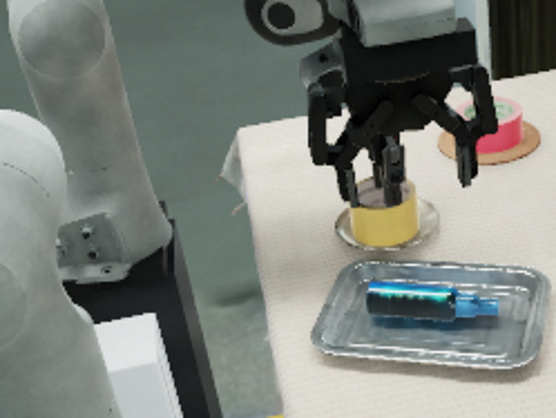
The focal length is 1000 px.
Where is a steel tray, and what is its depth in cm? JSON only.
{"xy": [528, 311], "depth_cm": 115.8}
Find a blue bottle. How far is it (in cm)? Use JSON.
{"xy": [380, 291], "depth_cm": 115.8}
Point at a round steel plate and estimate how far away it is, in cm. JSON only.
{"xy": [429, 217], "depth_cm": 135.3}
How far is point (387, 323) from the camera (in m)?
1.169
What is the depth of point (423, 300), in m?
1.142
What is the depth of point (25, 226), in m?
0.704
